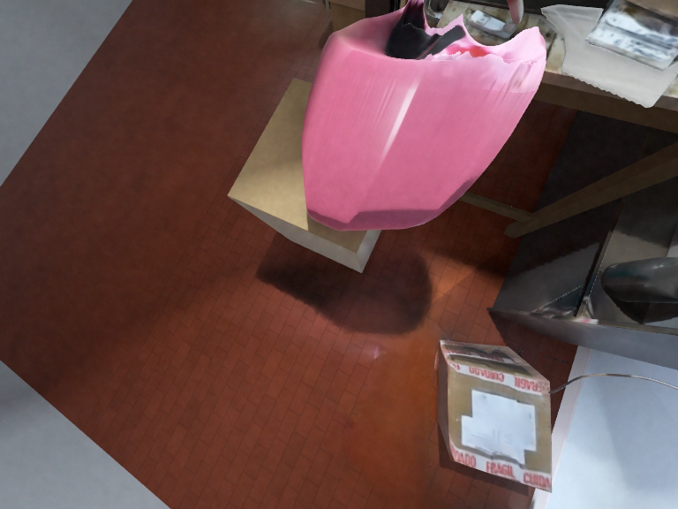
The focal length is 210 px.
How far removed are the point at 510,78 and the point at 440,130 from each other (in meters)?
0.100

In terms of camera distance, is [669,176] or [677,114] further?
[669,176]

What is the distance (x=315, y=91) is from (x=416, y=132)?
0.944 feet

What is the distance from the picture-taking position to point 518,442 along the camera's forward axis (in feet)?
2.552

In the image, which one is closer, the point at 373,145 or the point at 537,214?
the point at 373,145

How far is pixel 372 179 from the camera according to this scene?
0.405 meters

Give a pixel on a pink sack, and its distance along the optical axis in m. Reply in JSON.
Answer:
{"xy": [384, 85], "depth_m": 0.334}

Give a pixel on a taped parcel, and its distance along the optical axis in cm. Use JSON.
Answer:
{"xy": [485, 428], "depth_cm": 80.5}

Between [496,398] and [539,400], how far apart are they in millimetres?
145

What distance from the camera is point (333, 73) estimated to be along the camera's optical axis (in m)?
0.388

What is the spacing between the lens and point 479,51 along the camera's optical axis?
1.169 feet

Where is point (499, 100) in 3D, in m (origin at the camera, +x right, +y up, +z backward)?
(0.235, 0.226, -0.309)

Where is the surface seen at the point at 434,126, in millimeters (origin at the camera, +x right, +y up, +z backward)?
(154, 205, -338)

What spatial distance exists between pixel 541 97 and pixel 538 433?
1099 mm

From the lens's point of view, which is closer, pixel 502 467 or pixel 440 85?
pixel 440 85

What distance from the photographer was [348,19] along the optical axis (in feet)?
3.804

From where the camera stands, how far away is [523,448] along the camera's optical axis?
0.772 metres

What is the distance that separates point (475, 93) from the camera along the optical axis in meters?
0.308

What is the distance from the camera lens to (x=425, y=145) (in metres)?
0.355
